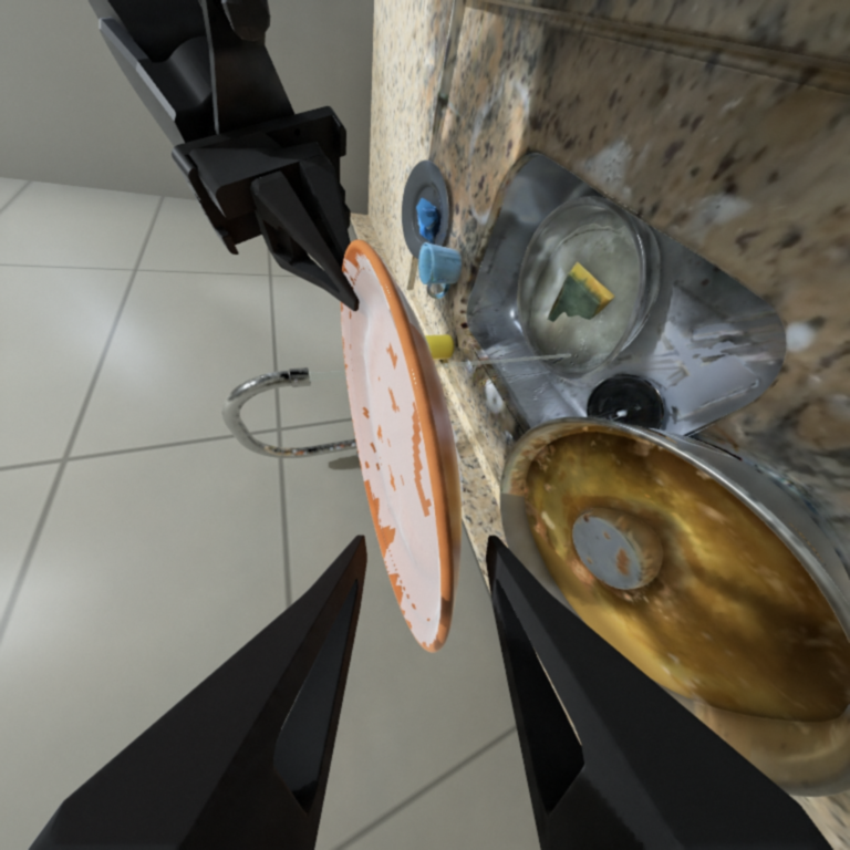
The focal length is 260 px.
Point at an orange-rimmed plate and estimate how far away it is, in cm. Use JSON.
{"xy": [415, 541], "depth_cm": 18.0}
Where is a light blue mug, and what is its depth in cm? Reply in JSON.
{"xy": [439, 266], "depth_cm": 53.9}
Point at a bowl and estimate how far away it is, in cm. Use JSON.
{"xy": [562, 242], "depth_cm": 45.4}
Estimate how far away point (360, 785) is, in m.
0.32
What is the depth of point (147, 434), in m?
0.48
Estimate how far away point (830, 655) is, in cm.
15.5
